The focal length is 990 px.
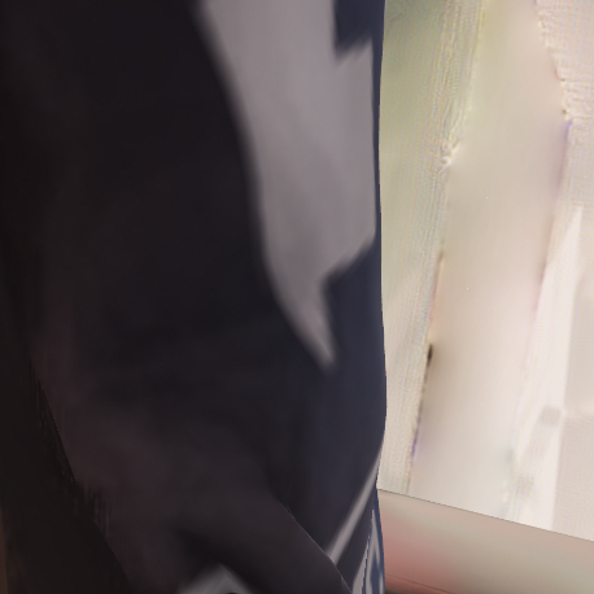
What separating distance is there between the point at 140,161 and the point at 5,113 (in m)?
0.016

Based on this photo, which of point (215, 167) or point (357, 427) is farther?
point (357, 427)

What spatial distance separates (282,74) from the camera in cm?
11.4

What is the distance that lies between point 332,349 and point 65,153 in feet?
0.154

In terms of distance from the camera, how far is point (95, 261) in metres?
0.116

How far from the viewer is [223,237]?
4.82 inches

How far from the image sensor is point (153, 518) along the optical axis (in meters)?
0.123

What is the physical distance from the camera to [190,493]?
127 millimetres

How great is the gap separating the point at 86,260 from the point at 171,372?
24mm

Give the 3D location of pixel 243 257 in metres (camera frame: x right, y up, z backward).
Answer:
(-0.007, 0.005, -0.126)

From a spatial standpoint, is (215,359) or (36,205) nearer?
(36,205)

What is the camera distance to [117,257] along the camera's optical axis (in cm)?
11.8

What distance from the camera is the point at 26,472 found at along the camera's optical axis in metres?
0.126

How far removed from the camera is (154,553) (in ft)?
0.398

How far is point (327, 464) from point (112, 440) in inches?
1.12

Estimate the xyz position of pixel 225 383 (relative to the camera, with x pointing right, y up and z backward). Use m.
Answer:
(-0.010, -0.012, -0.134)

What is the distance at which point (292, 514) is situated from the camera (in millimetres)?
127

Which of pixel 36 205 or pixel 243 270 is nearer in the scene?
pixel 36 205

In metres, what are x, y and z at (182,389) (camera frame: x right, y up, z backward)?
(-0.015, -0.012, -0.133)

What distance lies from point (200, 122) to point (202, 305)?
2.8cm

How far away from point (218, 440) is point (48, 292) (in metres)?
0.032
